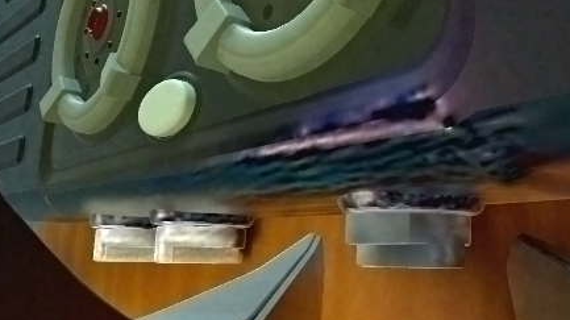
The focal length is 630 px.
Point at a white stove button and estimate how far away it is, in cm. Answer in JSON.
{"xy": [163, 117], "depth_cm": 18.4}
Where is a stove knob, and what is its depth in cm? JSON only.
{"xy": [423, 249], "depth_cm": 13.2}
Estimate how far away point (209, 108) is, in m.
0.17
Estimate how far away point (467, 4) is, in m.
0.11
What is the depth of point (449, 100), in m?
0.11
